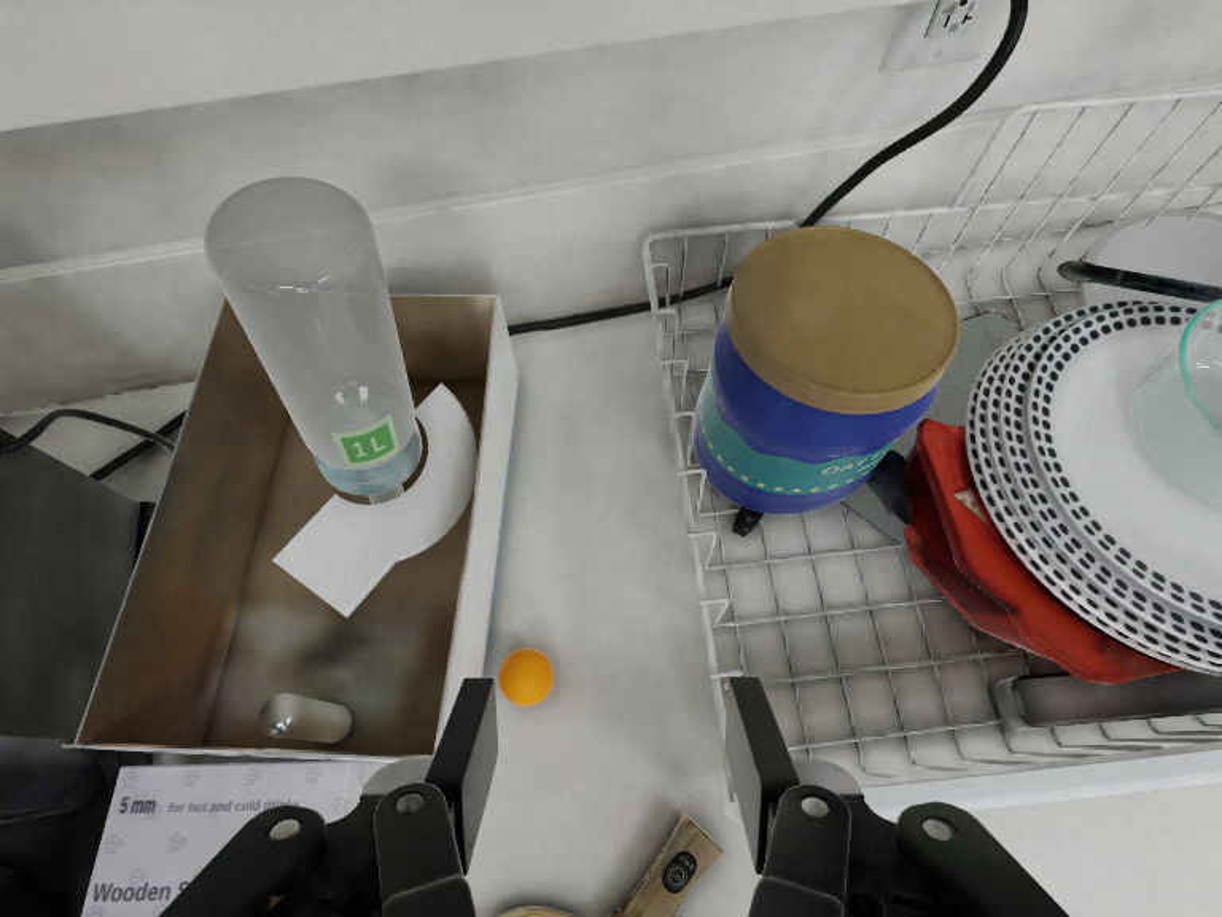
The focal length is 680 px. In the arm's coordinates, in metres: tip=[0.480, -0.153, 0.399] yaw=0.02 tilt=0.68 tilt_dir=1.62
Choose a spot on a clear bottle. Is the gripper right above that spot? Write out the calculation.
Clear bottle: at (319, 365)
Going straight down, the gripper lands at: (623, 747)
Offset right in the picture ≈ -0.141 m
Offset up in the picture ≈ 0.159 m
Picture right, in the arm's axes = (cos(yaw), sin(yaw)) = (cos(0.02), sin(0.02)) = (1.000, 0.020)
Picture up, in the arm's axes = (-sin(yaw), cos(yaw)) = (-0.020, 1.000)
Move = offset right × picture right + offset up × picture up = -0.141 × (1.000, 0.020) + 0.159 × (-0.020, 1.000) = (-0.144, 0.156) m
New position = tip + move = (0.480, -0.153) + (-0.144, 0.156) = (0.336, 0.003) m
Distance to move = √((-0.144)² + 0.156²) = 0.212 m
Lined up (within 0.02 m)? 0.212 ≥ 0.02, so no
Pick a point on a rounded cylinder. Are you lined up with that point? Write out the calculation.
Rounded cylinder: at (287, 714)
Going straight down, the gripper lands at: (623, 747)
Offset right in the picture ≈ -0.203 m
Offset up in the picture ≈ 0.015 m
Picture right, in the arm's axes = (cos(yaw), sin(yaw)) = (cos(0.02), sin(0.02)) = (1.000, 0.020)
Picture up, in the arm's axes = (-sin(yaw), cos(yaw)) = (-0.020, 1.000)
Move = offset right × picture right + offset up × picture up = -0.203 × (1.000, 0.020) + 0.015 × (-0.020, 1.000) = (-0.203, 0.011) m
New position = tip + move = (0.480, -0.153) + (-0.203, 0.011) = (0.277, -0.142) m
Distance to move = √((-0.203)² + 0.011²) = 0.203 m
Lined up (within 0.02 m)? 0.203 ≥ 0.02, so no
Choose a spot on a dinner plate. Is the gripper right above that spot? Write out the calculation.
Dinner plate: at (1020, 430)
Going straight down, the gripper lands at: (623, 747)
Offset right in the picture ≈ 0.287 m
Offset up in the picture ≈ 0.208 m
Picture right, in the arm's axes = (cos(yaw), sin(yaw)) = (cos(0.02), sin(0.02)) = (1.000, 0.020)
Picture up, in the arm's axes = (-sin(yaw), cos(yaw)) = (-0.020, 1.000)
Move = offset right × picture right + offset up × picture up = 0.287 × (1.000, 0.020) + 0.208 × (-0.020, 1.000) = (0.283, 0.214) m
New position = tip + move = (0.480, -0.153) + (0.283, 0.214) = (0.763, 0.061) m
Distance to move = √(0.283² + 0.214²) = 0.355 m
Lined up (within 0.02 m)? 0.355 ≥ 0.02, so no
